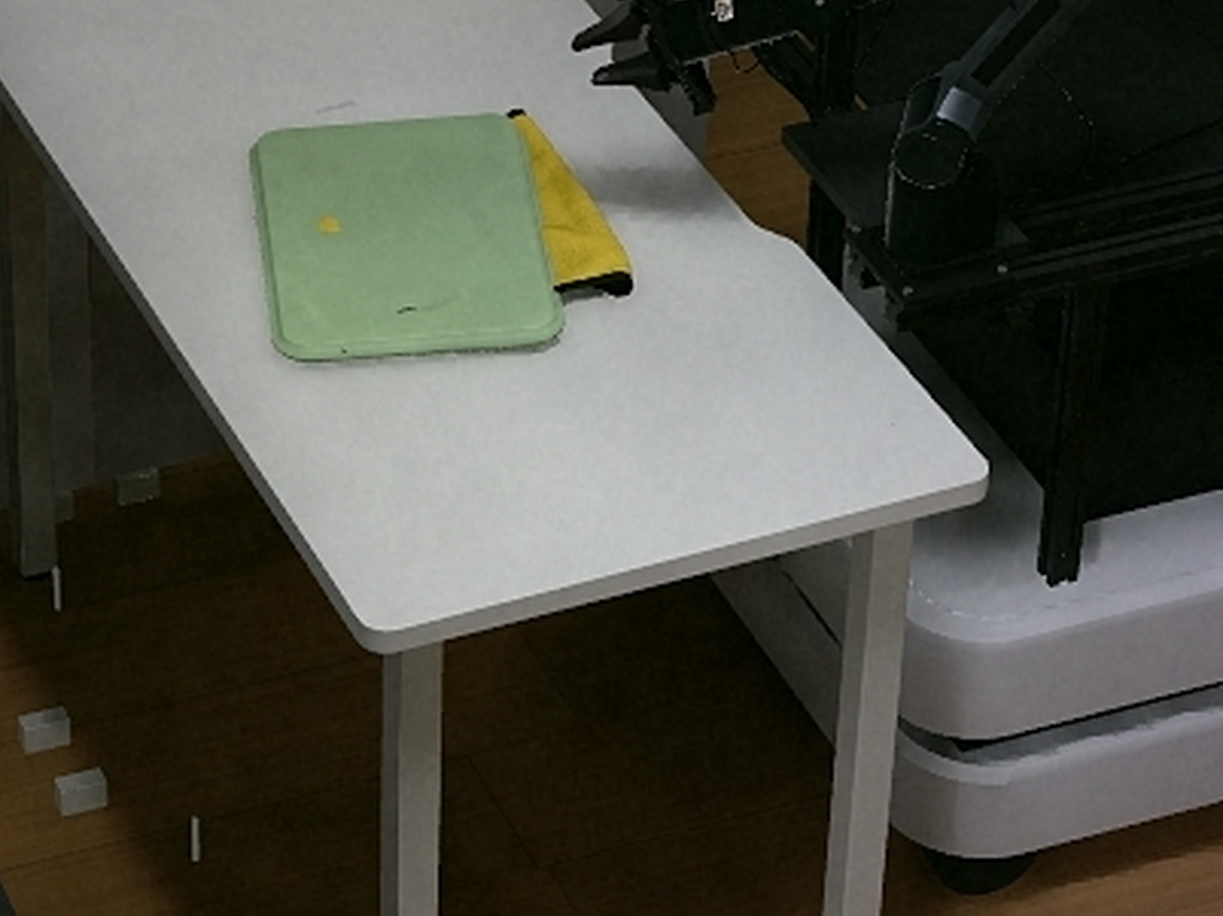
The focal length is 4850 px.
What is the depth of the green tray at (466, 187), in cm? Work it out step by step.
True span ≈ 25.8 cm
Opposite edges: (262, 248), (541, 227)
Apparent span = √((541 − 262)² + (248 − 227)²) = 280 px
Depth = focal length × true span / apparent span = 4850 × 25.8 / 280 = 446.9 cm
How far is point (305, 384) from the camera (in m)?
4.31
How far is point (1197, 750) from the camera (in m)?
4.80
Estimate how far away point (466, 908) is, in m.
4.84
